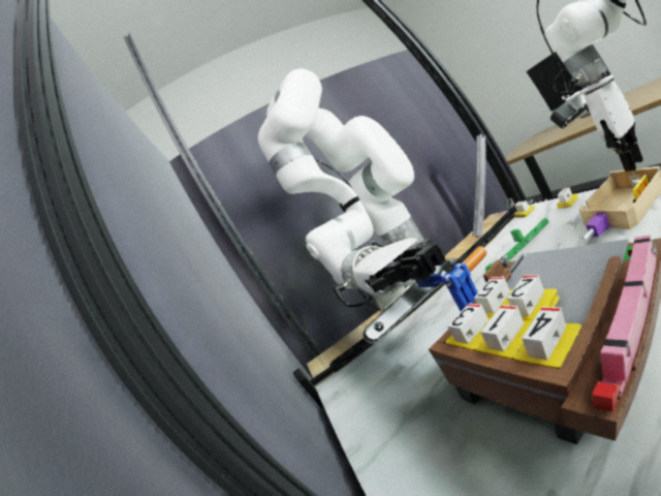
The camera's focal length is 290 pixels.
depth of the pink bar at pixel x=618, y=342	4.3 inches.
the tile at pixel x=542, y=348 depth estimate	6.5 inches.
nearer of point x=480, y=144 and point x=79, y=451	Point x=79, y=451.
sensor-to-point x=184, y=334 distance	8.8 inches.
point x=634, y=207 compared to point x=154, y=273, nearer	Point x=154, y=273.
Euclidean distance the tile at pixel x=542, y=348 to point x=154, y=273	13.2 inches.
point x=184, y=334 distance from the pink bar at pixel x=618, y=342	12.9 inches.
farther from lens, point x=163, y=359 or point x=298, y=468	Point x=298, y=468.
